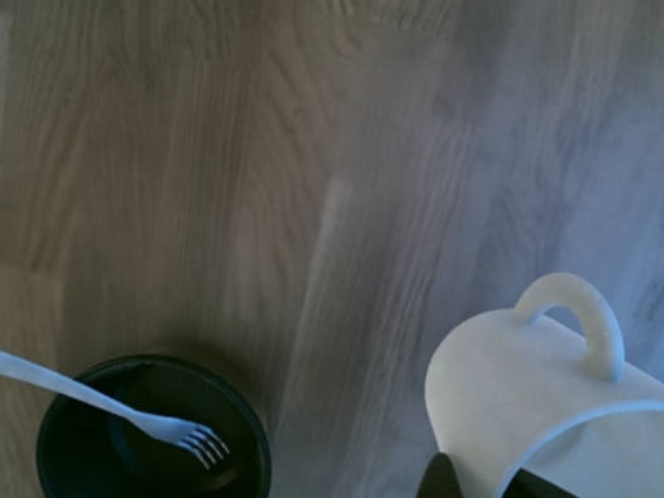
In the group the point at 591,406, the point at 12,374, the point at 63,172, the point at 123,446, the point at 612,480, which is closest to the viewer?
the point at 591,406

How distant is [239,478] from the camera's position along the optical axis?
238 millimetres

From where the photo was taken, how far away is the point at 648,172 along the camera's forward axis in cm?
19.4

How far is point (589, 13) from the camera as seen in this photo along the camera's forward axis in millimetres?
180

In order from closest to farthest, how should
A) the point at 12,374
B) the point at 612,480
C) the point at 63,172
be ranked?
the point at 612,480, the point at 12,374, the point at 63,172

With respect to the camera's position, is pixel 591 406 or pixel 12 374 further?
pixel 12 374

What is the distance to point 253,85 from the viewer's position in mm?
203

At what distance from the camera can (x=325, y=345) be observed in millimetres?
230

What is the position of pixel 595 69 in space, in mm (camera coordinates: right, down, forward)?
(150, -102, 186)

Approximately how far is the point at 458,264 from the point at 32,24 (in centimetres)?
28.6

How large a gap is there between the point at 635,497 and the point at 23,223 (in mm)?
336

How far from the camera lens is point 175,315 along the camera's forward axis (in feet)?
0.769

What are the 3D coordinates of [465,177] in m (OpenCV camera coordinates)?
(0.080, -0.043, 0.203)

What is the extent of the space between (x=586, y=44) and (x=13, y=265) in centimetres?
36.8

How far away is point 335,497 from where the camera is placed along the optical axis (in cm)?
25.1

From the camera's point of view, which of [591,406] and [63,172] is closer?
[591,406]

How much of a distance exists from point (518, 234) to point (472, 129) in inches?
2.71

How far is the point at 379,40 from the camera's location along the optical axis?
19.2 centimetres

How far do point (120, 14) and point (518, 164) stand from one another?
0.245m

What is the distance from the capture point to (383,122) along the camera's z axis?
20.1 centimetres

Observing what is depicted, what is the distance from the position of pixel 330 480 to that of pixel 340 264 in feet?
0.489

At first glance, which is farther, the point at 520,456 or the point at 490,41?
the point at 490,41

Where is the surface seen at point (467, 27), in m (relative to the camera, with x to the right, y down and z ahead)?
(0.077, -0.125, 0.187)
